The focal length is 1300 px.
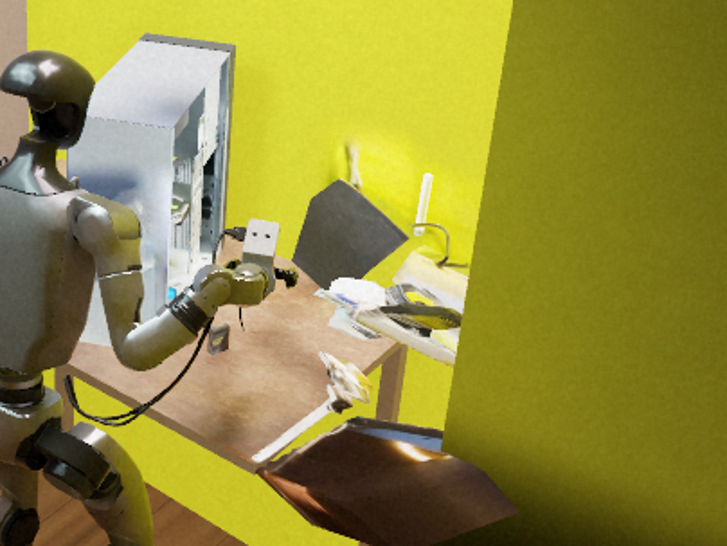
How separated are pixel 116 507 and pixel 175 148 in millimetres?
697

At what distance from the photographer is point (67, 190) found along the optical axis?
1.893 metres

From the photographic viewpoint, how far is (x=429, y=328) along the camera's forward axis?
2226 mm

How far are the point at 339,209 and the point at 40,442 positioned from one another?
2.249 ft

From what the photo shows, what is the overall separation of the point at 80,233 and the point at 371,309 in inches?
22.36

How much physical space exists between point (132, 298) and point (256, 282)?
183 millimetres

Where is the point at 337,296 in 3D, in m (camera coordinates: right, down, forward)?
(-0.044, 0.040, 2.216)

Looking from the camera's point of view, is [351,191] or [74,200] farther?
[351,191]

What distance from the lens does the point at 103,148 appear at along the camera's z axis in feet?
6.613

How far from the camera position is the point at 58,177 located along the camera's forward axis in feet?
6.272

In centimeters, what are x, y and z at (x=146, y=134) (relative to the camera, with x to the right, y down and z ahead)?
(-33.6, -21.5, 199.4)

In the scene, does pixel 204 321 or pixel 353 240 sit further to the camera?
pixel 353 240

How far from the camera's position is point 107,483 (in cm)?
210.0

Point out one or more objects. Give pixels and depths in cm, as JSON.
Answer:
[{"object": "dark flat panel", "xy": [366, 236], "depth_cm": 231.8}]

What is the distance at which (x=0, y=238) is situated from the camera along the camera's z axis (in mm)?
1900

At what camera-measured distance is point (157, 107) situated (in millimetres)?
2056

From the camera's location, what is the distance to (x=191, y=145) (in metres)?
2.418

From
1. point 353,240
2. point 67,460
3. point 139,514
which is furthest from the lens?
point 353,240
